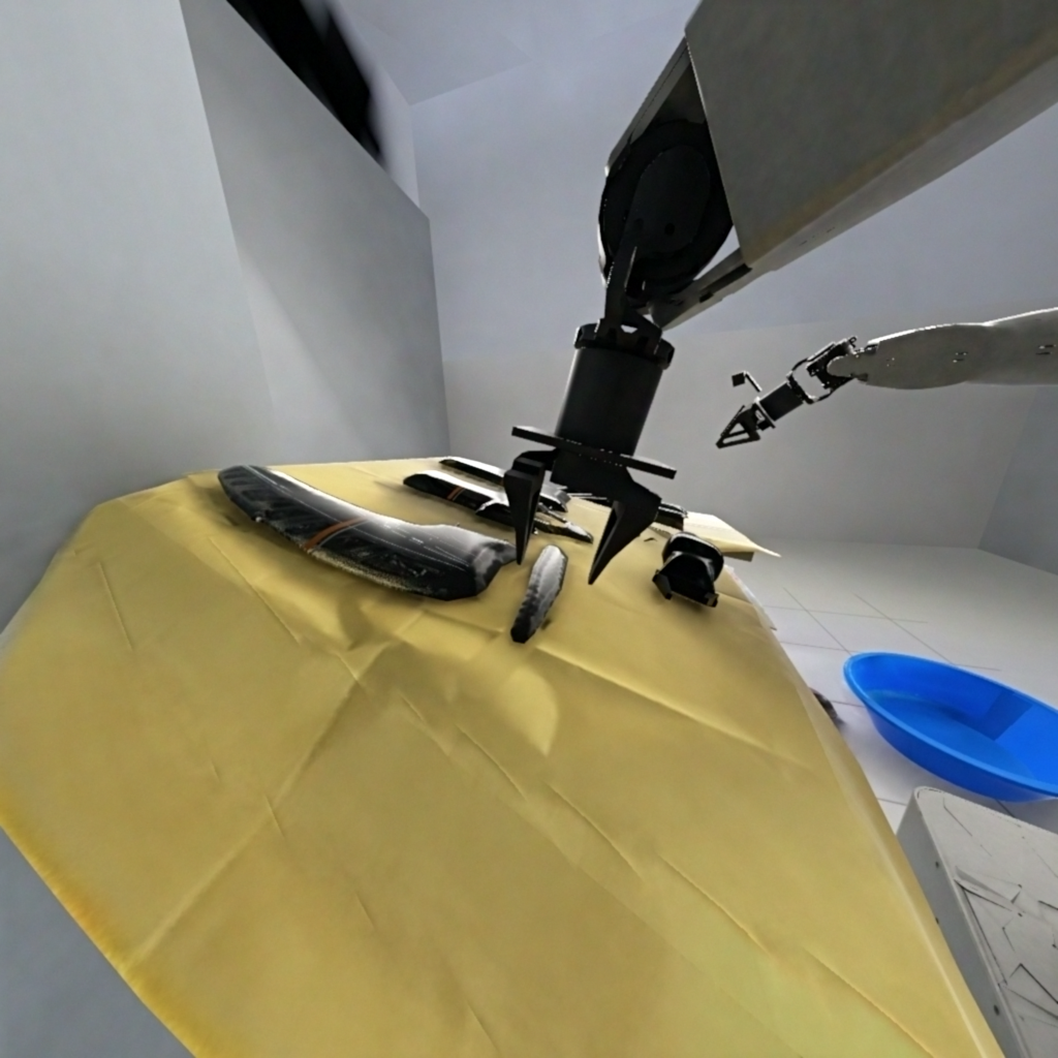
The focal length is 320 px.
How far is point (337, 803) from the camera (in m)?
0.125
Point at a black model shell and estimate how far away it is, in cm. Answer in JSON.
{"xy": [690, 577], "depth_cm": 30.7}
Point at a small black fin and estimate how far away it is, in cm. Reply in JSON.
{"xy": [523, 627], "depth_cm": 20.7}
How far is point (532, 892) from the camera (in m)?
0.109
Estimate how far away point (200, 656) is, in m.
0.164
